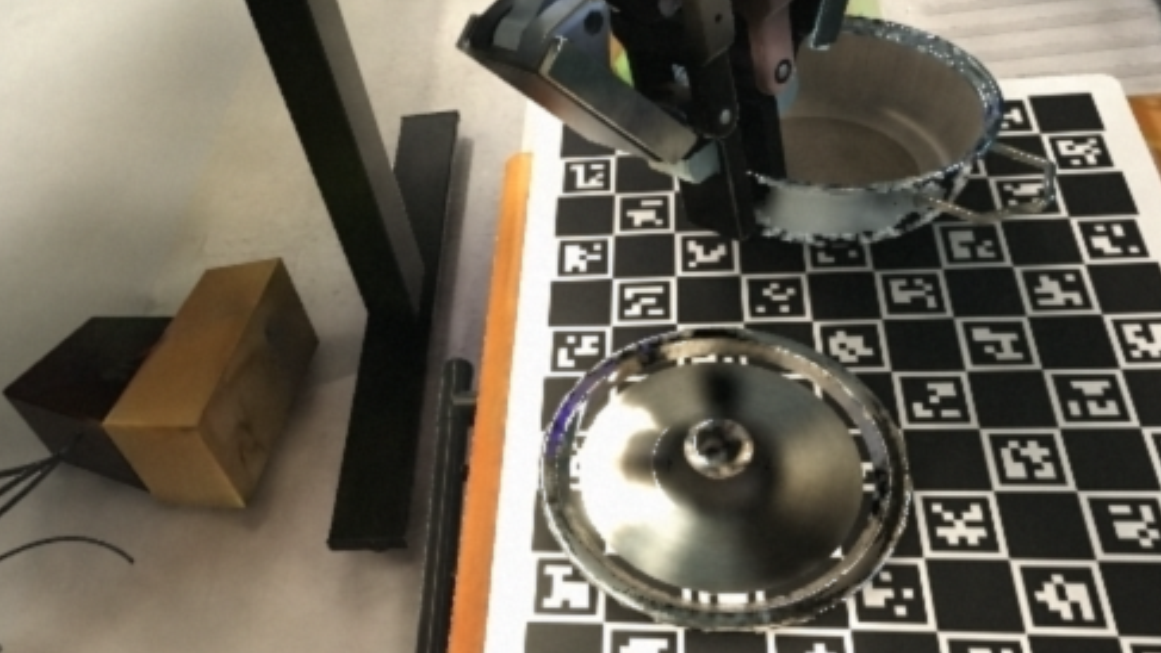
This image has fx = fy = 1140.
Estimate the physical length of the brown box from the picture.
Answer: 26.2 centimeters
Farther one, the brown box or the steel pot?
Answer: the brown box
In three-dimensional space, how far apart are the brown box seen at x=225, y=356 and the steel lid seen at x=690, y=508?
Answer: 80.9 centimeters
